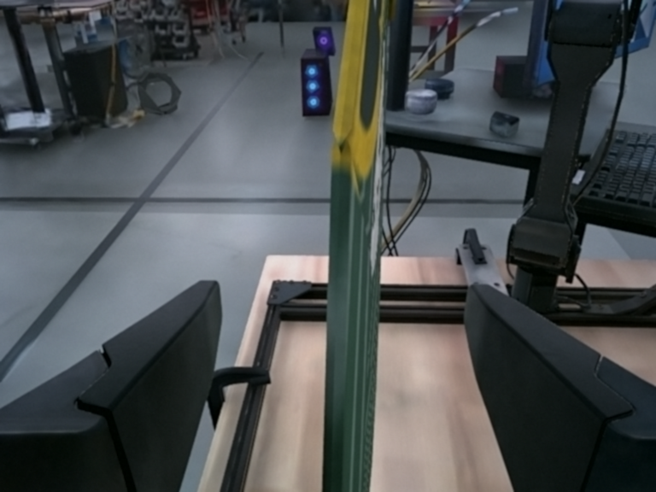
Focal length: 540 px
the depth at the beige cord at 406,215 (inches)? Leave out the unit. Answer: 53.6
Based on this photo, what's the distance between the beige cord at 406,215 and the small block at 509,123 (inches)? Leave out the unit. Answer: 16.3
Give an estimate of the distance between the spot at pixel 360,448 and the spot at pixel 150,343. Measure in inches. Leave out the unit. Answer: 3.2
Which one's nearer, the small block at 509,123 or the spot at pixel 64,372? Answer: spot at pixel 64,372
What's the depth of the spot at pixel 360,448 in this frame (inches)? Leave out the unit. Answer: 5.8
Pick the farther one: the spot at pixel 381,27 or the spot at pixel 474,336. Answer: spot at pixel 381,27
